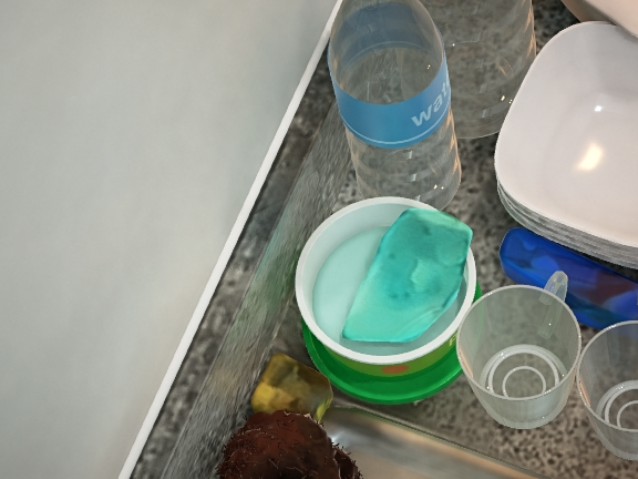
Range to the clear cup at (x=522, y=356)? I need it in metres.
1.78 metres
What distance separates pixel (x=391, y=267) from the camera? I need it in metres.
1.76 metres
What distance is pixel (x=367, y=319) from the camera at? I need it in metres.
1.76 metres
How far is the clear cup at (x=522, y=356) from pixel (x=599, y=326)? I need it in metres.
0.06 metres
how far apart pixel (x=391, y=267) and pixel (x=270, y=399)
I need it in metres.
0.12 metres
